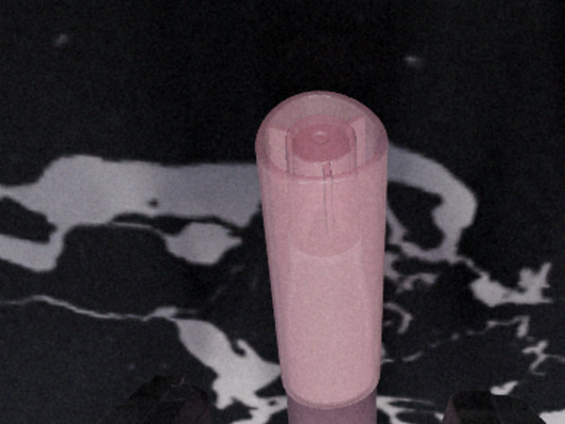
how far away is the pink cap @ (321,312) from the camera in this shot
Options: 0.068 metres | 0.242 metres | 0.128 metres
0.128 metres

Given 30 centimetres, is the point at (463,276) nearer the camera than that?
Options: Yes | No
Yes

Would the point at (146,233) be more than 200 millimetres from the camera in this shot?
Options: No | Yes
No

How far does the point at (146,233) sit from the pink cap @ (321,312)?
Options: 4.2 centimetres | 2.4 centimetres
2.4 centimetres

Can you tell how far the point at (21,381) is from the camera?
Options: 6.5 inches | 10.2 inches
6.5 inches

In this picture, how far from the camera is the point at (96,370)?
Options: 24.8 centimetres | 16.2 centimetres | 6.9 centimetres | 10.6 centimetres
16.2 centimetres

